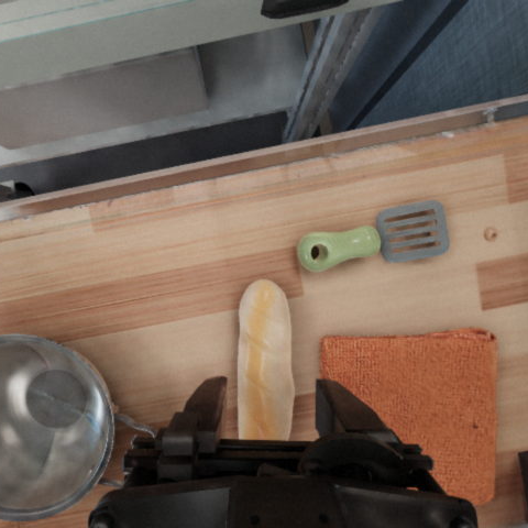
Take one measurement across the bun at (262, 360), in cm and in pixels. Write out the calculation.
Actual size ~ 2.9 cm
Endpoints: (237, 360), (290, 360)
Size in pixels = 290 - 237 = 53 px
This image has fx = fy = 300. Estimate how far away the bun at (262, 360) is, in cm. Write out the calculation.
Distance = focal length * actual size / size in pixels = 300 * 2.9 / 53 = 16.4 cm
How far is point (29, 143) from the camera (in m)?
0.487
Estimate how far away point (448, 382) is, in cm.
17.4
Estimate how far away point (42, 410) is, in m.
0.181
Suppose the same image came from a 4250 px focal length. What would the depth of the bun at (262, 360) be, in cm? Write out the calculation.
Distance = focal length * actual size / size in pixels = 4250 * 2.9 / 53 = 232.5 cm
